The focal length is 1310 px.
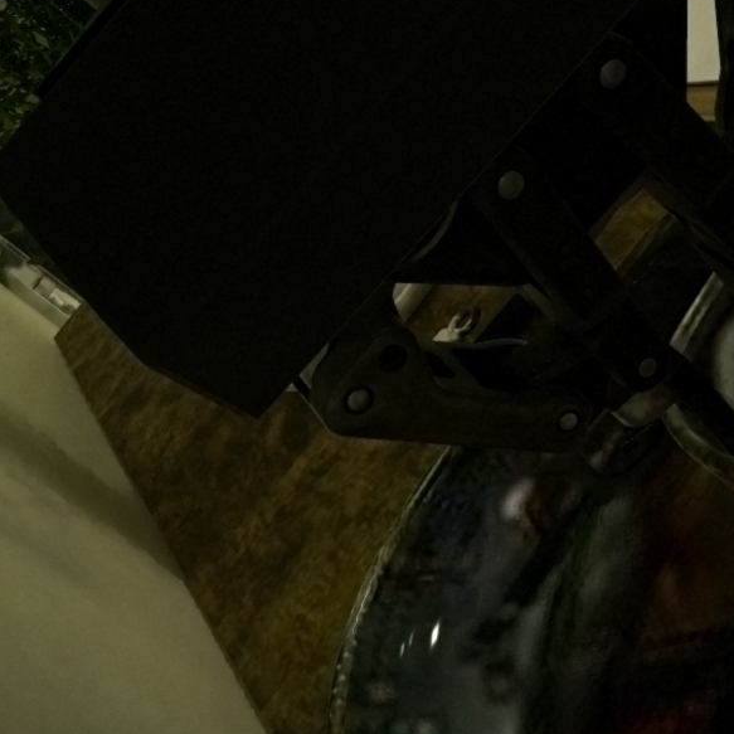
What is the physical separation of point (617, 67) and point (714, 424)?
0.296 ft

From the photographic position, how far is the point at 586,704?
40.1cm

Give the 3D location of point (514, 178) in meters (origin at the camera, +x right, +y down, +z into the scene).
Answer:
(0.025, -0.032, 0.225)

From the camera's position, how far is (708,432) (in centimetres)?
29.3

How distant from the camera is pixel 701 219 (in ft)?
0.83

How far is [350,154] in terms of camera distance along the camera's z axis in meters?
0.12

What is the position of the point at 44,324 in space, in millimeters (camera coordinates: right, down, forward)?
(-448, -59, 1845)

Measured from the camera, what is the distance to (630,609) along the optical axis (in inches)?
16.61

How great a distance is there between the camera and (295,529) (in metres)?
0.70

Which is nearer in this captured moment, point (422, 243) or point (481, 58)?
point (481, 58)

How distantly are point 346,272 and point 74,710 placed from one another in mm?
333

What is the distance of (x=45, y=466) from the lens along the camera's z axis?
2.650 feet

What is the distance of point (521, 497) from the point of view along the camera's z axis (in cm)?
49.0

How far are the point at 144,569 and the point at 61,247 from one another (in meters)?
0.62

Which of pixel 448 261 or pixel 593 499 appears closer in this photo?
pixel 448 261

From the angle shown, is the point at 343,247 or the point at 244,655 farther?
the point at 244,655

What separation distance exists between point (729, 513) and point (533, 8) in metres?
0.32

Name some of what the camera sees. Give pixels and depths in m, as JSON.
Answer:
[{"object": "potted plant", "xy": [33, 1], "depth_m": 0.733}]
